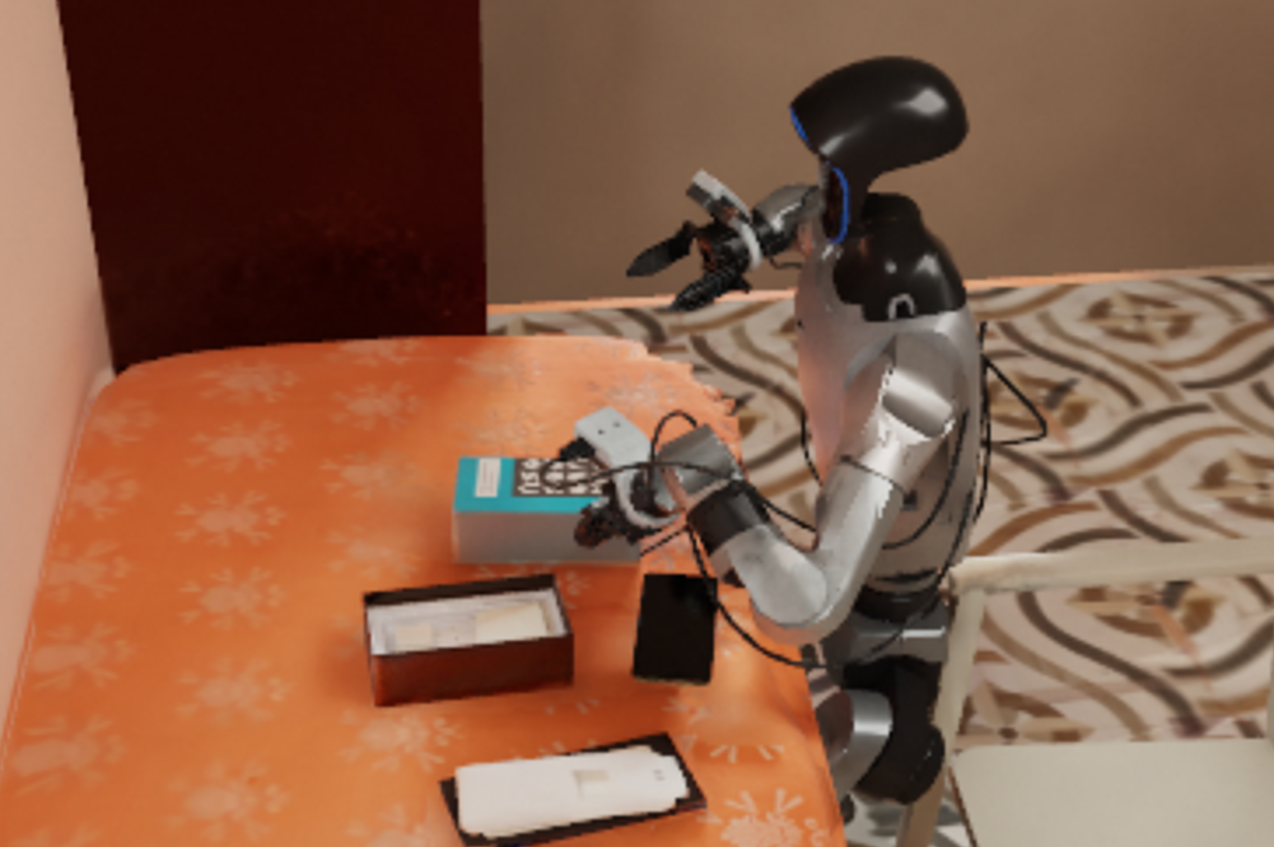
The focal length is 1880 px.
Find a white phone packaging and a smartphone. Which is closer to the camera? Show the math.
White phone packaging: at (498, 799), depth ~ 156.3 cm
Smartphone: at (687, 631), depth ~ 175.0 cm
Depths: 156.3 < 175.0
Answer: white phone packaging
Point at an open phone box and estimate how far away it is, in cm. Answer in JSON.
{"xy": [386, 670], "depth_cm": 167.4}
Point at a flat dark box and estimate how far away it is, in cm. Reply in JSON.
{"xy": [530, 838], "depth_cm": 154.1}
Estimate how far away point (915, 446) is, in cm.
151.4
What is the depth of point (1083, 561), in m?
2.001
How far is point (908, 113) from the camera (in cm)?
149.9
